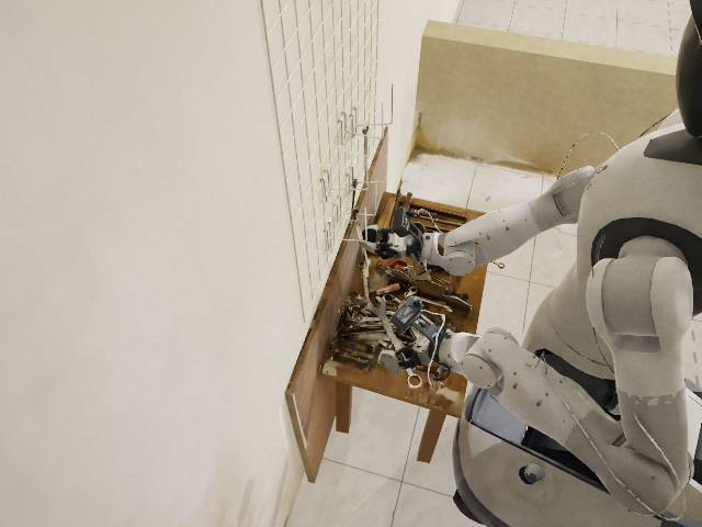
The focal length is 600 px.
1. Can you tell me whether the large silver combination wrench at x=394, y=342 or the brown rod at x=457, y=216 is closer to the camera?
large silver combination wrench
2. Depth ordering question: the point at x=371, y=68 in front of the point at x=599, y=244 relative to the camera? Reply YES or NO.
NO
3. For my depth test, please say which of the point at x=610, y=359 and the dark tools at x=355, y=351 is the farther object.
dark tools at x=355, y=351
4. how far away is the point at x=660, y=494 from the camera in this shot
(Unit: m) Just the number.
0.87
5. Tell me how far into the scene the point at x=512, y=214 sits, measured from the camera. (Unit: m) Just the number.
1.42
